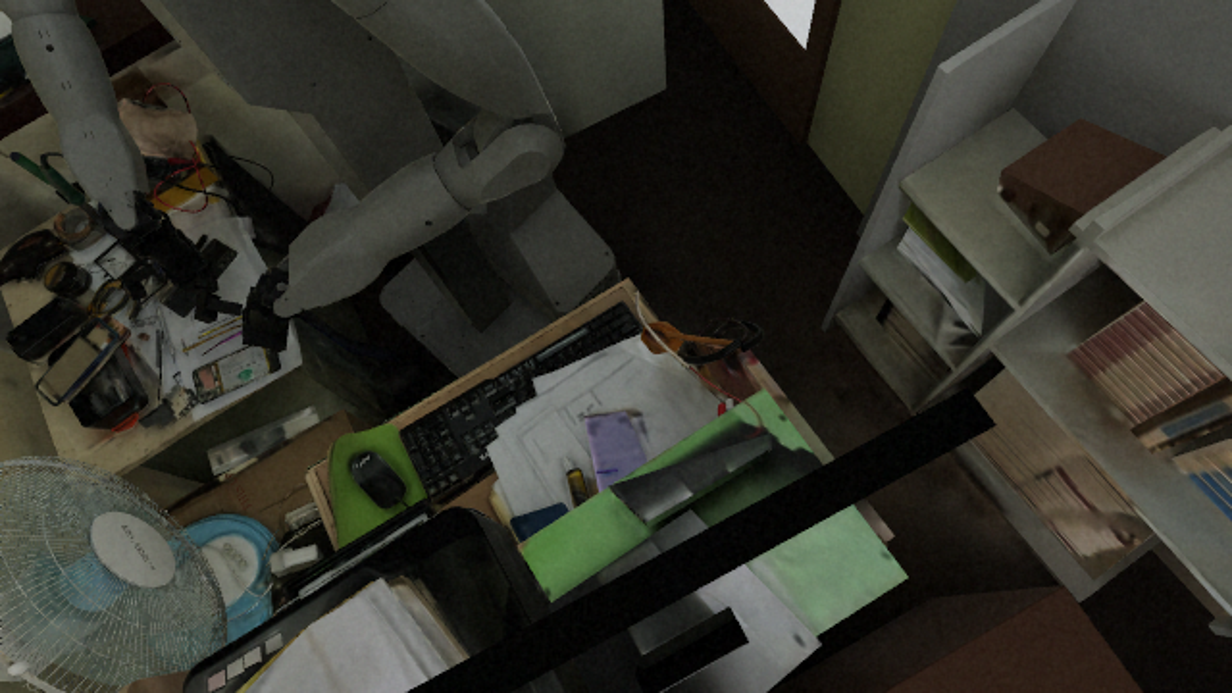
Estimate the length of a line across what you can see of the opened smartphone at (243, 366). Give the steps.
Actual span ≈ 9.6 cm
Endpoints: (219, 377), (267, 356)
Span in pixels = sqrt((267 - 219)^2 + (377 - 356)^2) = 52 px
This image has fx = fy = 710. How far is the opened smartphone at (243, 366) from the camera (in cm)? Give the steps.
Depth = focal length * actual span / span in pixels = 710 * 9.6 / 52 = 131.1 cm
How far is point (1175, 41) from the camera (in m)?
1.05
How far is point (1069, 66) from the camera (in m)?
1.22
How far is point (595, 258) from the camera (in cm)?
178.8
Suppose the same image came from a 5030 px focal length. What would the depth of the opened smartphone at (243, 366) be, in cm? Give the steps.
Depth = focal length * actual span / span in pixels = 5030 * 9.6 / 52 = 928.6 cm
